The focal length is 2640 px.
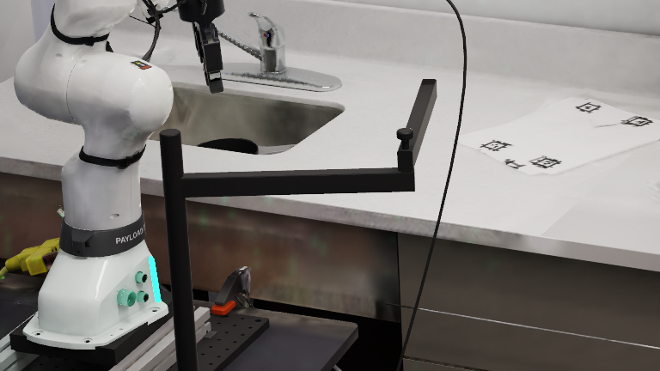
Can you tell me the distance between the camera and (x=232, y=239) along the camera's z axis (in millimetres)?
4109

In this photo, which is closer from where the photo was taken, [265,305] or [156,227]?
[156,227]

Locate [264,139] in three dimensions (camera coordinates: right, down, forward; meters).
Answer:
(-0.112, -0.079, 4.513)

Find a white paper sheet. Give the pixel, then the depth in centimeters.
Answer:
(575, 131), 421.2 centimeters

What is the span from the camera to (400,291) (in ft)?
13.111

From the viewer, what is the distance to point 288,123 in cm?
447.7

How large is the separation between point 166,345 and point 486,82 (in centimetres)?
95.4

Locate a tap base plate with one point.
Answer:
(253,72)

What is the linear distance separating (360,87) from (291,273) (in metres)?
0.507

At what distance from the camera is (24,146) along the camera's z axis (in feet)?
14.038

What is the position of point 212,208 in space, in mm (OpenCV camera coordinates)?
(-182, 35, 4106)

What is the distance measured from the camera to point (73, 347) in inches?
145.80

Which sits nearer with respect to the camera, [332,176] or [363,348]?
[332,176]

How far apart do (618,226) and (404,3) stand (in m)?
0.836

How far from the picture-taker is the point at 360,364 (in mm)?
4600

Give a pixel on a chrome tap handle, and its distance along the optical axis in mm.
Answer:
(277, 37), 4468 mm

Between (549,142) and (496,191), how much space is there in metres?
0.217

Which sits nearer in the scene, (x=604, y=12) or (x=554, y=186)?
(x=554, y=186)

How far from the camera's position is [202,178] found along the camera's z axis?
11.124 feet

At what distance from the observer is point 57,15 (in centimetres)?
367.9
